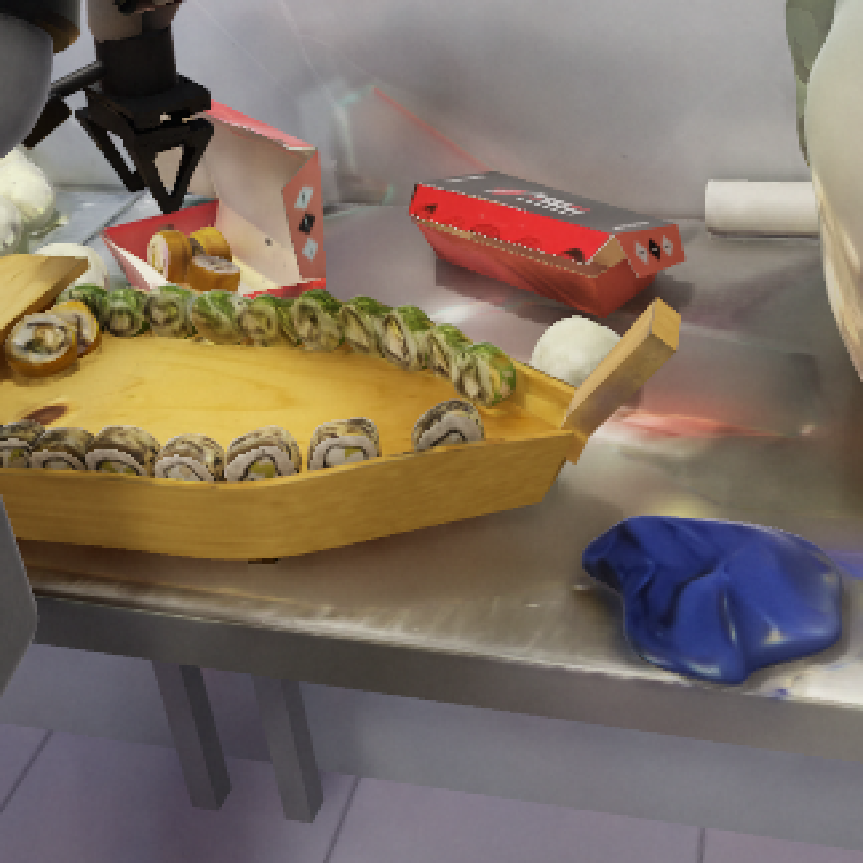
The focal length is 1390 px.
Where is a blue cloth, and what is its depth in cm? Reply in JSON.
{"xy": [717, 594], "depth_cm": 76.2}
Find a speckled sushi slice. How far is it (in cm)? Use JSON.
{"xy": [273, 458], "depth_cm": 81.3}
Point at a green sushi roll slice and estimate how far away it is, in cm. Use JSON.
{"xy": [476, 386], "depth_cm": 89.7}
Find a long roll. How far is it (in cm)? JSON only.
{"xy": [746, 209], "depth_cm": 121.3}
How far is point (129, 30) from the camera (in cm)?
101.6
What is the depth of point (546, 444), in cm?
83.6
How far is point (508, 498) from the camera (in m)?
0.865
